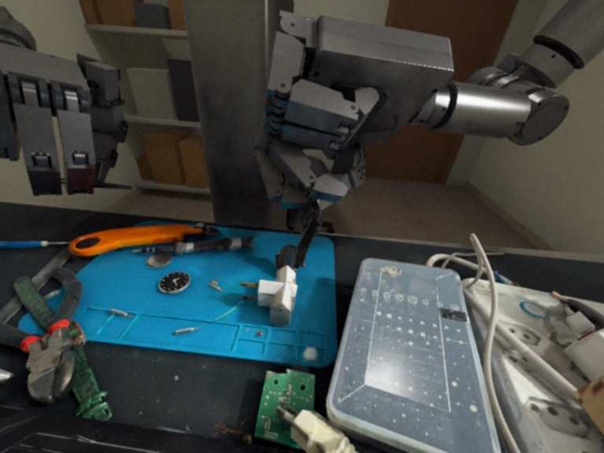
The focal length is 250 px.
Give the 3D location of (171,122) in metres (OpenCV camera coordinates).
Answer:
(-0.880, -0.702, 1.681)

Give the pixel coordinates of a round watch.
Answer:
(181, 281)

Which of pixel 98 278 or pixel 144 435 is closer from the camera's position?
pixel 144 435

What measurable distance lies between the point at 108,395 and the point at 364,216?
1894 mm

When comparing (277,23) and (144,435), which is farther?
(277,23)

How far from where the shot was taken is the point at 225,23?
37.0 centimetres

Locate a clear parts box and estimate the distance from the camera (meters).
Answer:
(424,325), 0.189 meters

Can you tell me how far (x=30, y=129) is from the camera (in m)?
0.239

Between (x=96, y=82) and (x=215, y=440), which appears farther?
(x=96, y=82)

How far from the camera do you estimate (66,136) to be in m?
0.257

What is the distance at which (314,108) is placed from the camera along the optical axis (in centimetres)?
18.8

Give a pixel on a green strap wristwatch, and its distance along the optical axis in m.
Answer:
(94,406), 0.178 m

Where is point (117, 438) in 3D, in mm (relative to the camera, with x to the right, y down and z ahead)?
(-112, 129, 152)

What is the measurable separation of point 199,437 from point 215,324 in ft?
0.302

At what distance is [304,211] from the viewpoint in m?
0.287

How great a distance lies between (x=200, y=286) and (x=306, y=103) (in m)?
0.218

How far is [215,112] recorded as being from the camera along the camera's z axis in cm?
44.2

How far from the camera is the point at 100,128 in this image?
1.190ft

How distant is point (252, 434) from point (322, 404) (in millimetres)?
53

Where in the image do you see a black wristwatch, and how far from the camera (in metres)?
(311, 220), 0.270 metres

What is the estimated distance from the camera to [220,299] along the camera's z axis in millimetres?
266
